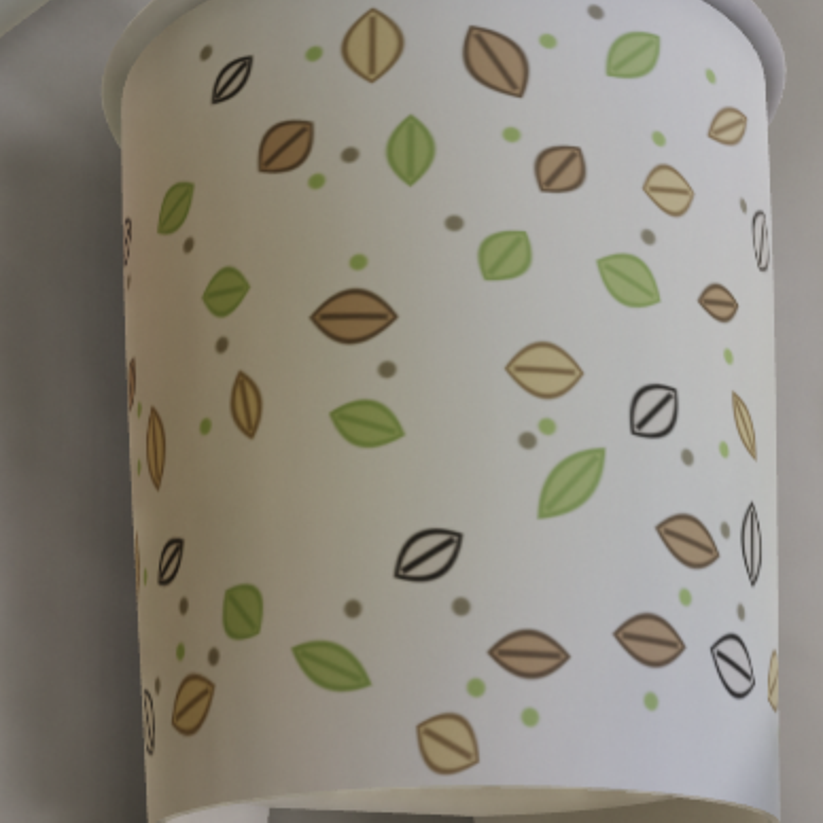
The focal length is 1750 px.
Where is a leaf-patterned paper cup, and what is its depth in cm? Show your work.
Position in the image: (336, 355)
Edges: (127, 366), (773, 366)
Apparent size = 773 - 127 = 646 px
True size ≈ 5.6 cm
Depth = focal length × true size / apparent size = 1750 × 5.6 / 646 = 15.2 cm
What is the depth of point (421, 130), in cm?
14.2
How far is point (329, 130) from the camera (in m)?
0.144
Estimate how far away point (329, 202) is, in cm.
14.2
